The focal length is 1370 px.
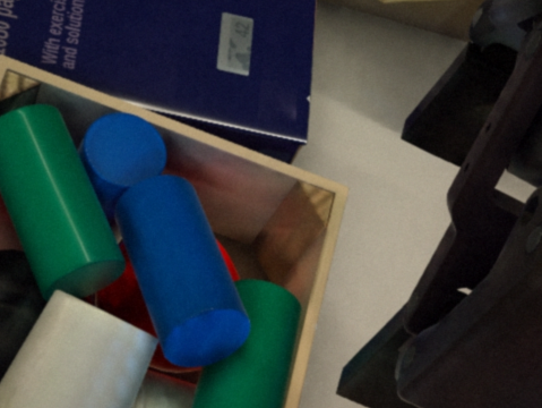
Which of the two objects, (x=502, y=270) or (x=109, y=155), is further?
(x=109, y=155)

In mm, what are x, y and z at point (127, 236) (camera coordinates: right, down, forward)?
(-48, 11, 458)

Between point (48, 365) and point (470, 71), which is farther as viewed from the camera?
point (48, 365)

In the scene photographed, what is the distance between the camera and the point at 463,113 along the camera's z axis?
0.353m

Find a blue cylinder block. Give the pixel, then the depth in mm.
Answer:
(199, 283), 433 mm

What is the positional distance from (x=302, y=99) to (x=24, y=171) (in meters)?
0.123

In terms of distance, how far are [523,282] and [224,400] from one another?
22.4 centimetres

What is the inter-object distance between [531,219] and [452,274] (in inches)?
1.43

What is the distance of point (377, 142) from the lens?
22.88 inches

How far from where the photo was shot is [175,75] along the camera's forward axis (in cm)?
51.1

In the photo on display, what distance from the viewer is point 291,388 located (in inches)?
17.76

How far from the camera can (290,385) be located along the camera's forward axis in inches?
17.78

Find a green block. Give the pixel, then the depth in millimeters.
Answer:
(32, 144), 452 millimeters

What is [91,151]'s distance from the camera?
46.4 cm

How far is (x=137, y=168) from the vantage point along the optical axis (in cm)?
46.8

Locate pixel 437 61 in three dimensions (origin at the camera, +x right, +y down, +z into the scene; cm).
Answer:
(7.4, -6.3, 60.9)

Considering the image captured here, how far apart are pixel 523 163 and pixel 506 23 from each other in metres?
0.054

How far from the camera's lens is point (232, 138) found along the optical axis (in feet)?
1.690

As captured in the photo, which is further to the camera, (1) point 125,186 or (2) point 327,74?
(2) point 327,74
